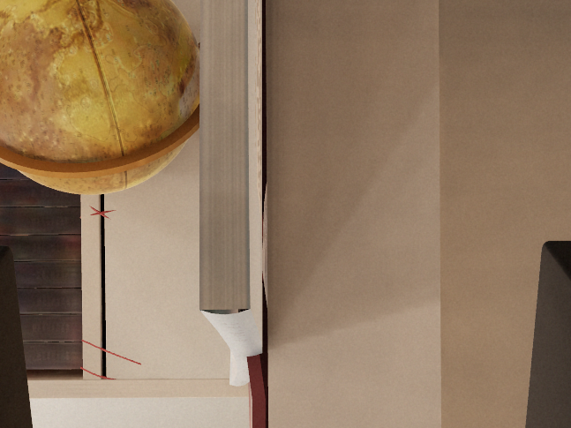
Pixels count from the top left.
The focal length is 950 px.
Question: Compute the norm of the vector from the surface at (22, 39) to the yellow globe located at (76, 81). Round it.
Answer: Roughly 0.06 m.

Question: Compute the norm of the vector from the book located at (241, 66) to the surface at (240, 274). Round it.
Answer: Roughly 0.02 m.

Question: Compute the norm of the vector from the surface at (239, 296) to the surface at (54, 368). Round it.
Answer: Roughly 0.92 m.

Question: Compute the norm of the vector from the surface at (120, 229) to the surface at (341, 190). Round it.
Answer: Roughly 0.83 m.

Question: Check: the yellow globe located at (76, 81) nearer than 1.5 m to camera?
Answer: Yes.

